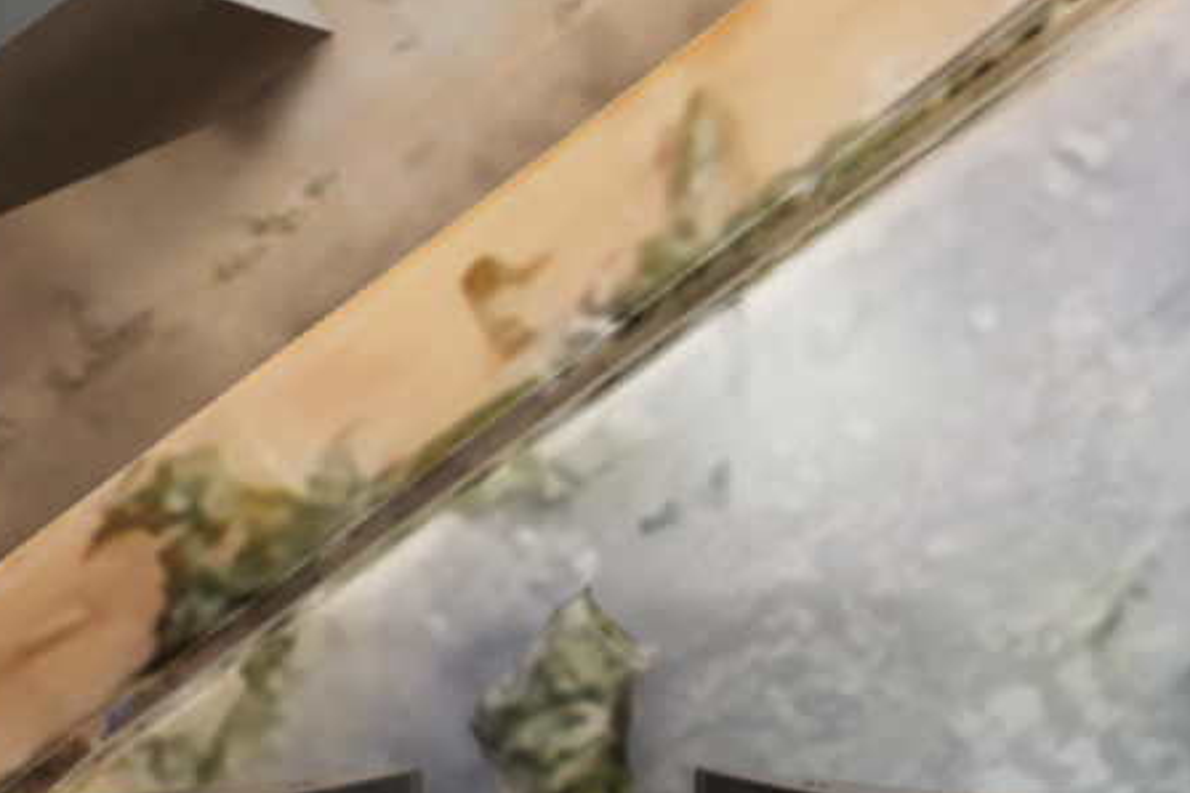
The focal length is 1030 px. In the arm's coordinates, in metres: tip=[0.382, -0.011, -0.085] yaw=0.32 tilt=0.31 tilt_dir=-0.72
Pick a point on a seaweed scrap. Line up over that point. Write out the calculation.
Seaweed scrap: pixel (557, 791)
Where the gripper would land: (547, 741)
Gap right in the picture ≈ 0.002 m
Gap up in the picture ≈ -0.008 m
Picture right, in the arm's axes = (cos(yaw), sin(yaw)) = (cos(0.32), sin(0.32)) = (0.949, 0.315)
Picture up, in the arm's axes = (-sin(yaw), cos(yaw)) = (-0.315, 0.949)
Move = gap right × picture right + gap up × picture up = 0.002 × (0.949, 0.315) + (-0.008) × (-0.315, 0.949) = (0.004, -0.007) m
Target = tip + move = (0.382, -0.011) + (0.004, -0.007) = (0.386, -0.018) m
Length of the move = √(0.004² + (-0.007)²) = 0.008 m
Lined up before the move (within 0.02 m)? 0.008 < 0.02, so yes
